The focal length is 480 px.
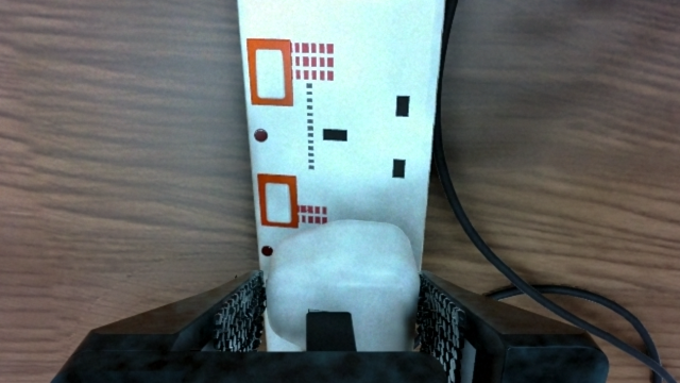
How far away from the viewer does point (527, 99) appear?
186 millimetres

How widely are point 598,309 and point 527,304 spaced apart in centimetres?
3.5

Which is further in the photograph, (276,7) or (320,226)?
(320,226)

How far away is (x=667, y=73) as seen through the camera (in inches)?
7.15

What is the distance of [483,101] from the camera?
0.186 m

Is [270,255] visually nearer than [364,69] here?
No

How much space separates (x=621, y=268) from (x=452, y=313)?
0.481 ft

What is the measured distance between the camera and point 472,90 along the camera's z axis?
184 mm

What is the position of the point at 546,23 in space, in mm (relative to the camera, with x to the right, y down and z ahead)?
(75, -61, 174)

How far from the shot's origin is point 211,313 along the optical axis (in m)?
0.113

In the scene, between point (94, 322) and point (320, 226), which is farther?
point (94, 322)

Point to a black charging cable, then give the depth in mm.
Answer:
(601, 300), 224 mm

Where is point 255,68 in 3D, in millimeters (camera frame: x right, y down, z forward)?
(-27, -40, 155)

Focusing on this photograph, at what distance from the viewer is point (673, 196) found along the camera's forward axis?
0.204m

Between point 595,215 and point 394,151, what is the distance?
107mm

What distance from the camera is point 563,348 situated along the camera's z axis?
89 mm

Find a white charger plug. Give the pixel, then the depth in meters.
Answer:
(378, 266), 0.145 meters

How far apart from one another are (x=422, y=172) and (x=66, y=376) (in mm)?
117

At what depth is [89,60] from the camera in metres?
0.179
